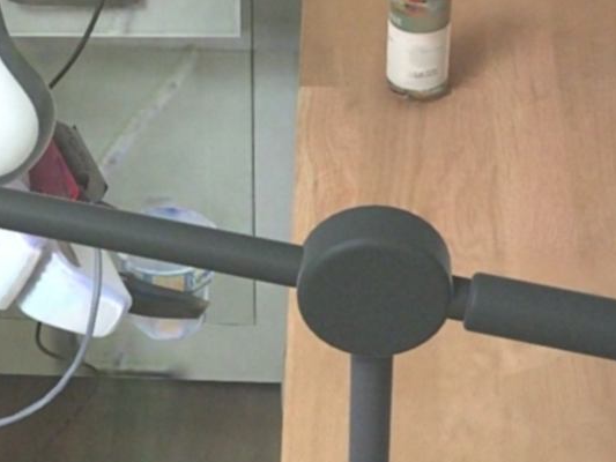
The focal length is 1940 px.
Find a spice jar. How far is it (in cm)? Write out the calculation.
Position in the image: (415, 34)
Edge pixels: (388, 43), (449, 45)
Span in pixels = sqrt((449 - 388)**2 + (45 - 43)**2) = 61 px
Physical span ~ 4.6 cm
Distance from the camera = focal length * physical span / span in pixels = 1940 * 4.6 / 61 = 146.3 cm
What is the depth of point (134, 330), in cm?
257.5
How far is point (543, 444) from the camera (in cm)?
121.8
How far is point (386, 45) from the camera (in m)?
1.596
